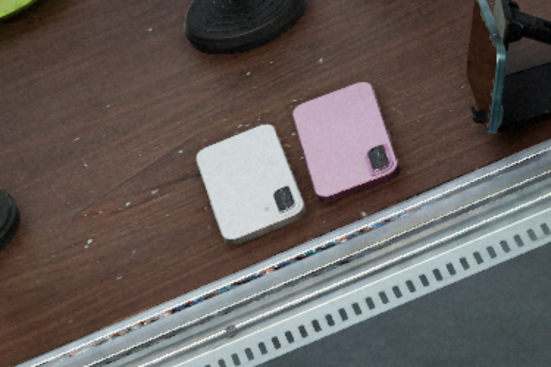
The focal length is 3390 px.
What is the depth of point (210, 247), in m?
2.748
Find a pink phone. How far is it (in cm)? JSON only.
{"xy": [354, 124], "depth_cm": 280.1}
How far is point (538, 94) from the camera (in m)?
2.737
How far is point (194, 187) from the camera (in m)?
2.829
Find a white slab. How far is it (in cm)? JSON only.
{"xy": [250, 209], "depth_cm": 275.7}
